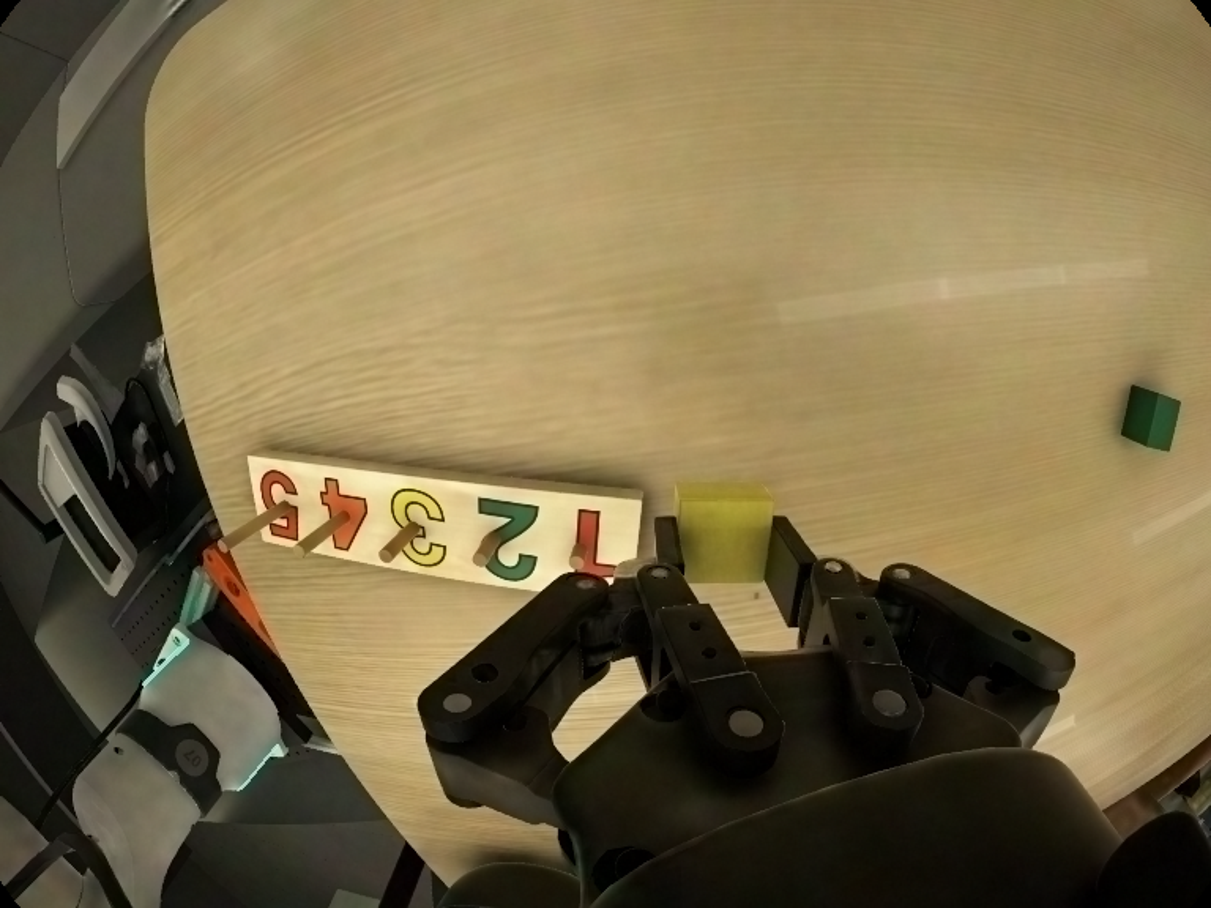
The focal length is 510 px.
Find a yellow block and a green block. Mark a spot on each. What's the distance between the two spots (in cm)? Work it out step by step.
Yellow block: pixel (716, 509), depth ≈ 15.5 cm
Green block: pixel (1153, 426), depth ≈ 16.6 cm
Offset across the image ≈ 27.3 cm
Depth offset = 16.6 - 15.5 = 1.1 cm
Distance = √(offset across the image² + depth offset²) = √(27.3² + 1.1²) = 27.3 cm
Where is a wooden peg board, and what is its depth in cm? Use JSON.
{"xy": [565, 519], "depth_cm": 22.5}
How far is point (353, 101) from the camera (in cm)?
18.4
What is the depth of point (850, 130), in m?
0.171
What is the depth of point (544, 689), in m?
0.094
